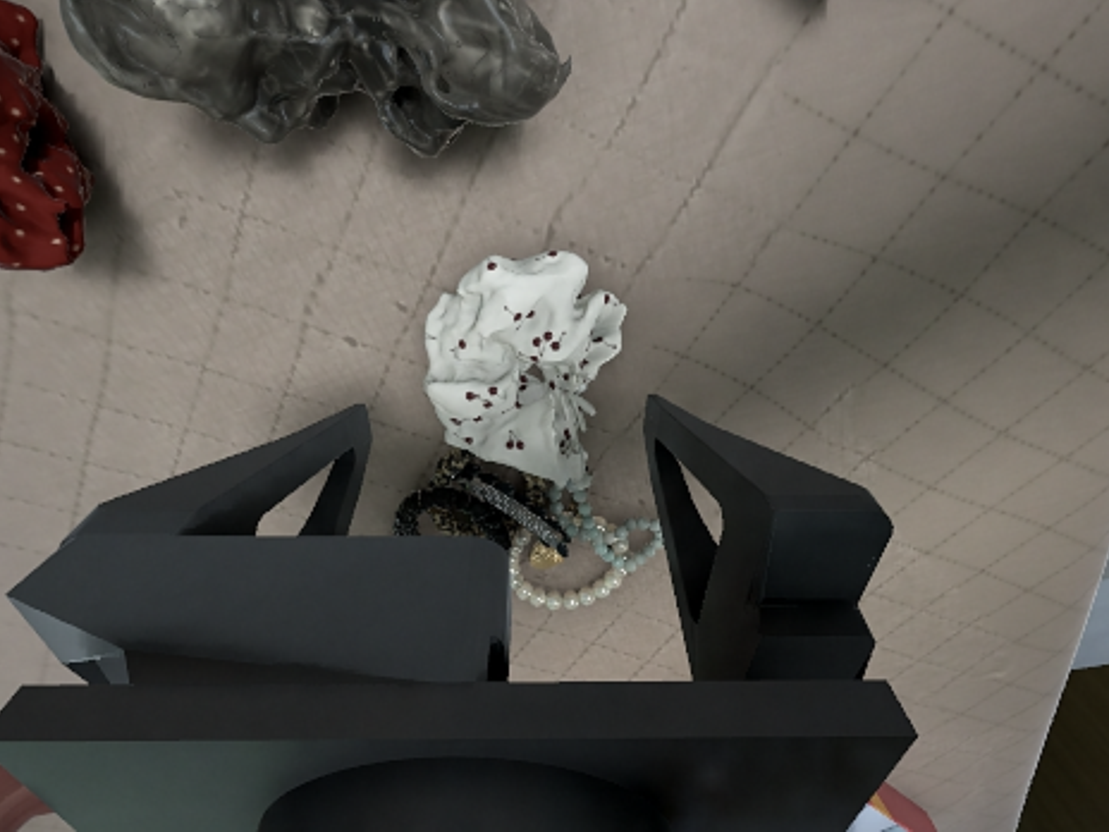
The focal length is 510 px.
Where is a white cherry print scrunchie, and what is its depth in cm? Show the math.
Pixel: (488, 374)
Endpoints: (495, 461), (540, 253)
Apparent size = √((540 − 495)² + (461 − 253)²) = 213 px
Actual size ≈ 7.6 cm
Depth = focal length × actual size / apparent size = 510 × 7.6 / 213 = 18.2 cm
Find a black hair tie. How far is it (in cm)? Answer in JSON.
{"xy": [405, 515], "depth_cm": 23.1}
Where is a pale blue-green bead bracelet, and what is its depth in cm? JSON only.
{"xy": [586, 536], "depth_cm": 23.4}
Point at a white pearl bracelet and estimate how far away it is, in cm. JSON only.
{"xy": [558, 601], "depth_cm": 27.0}
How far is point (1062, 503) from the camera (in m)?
0.237
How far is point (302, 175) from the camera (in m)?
0.175
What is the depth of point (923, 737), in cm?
33.8
